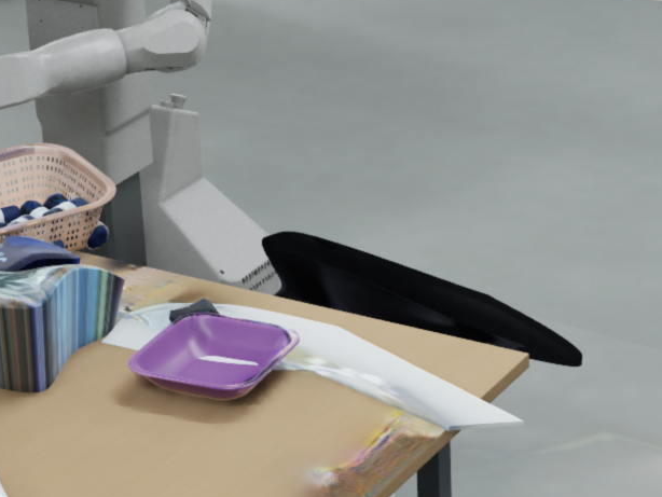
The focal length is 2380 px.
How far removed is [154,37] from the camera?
4.362 meters

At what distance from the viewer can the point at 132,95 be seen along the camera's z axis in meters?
4.747

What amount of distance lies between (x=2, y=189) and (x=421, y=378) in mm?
1007

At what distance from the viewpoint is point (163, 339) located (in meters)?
3.767

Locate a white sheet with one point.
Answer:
[361, 367]

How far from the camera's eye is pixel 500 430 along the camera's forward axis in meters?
5.029

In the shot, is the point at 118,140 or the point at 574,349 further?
the point at 118,140

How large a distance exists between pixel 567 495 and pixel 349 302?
670 mm

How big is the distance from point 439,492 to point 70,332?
0.644 m

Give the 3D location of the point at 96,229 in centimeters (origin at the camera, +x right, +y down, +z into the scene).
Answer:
(-41.3, -3.4, 419.4)

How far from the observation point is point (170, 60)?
4.390 metres

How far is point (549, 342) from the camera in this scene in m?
4.312

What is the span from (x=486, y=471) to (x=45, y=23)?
1.275 metres

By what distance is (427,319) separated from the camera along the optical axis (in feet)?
14.509

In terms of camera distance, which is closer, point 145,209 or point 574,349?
point 574,349

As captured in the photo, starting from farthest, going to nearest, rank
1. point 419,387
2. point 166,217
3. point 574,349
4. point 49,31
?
point 166,217 > point 49,31 > point 574,349 > point 419,387

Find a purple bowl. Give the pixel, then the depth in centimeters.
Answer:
[181,344], 379.7 centimeters

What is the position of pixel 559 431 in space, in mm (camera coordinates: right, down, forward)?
(480, 386, 5014)

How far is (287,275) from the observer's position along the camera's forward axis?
450.1cm
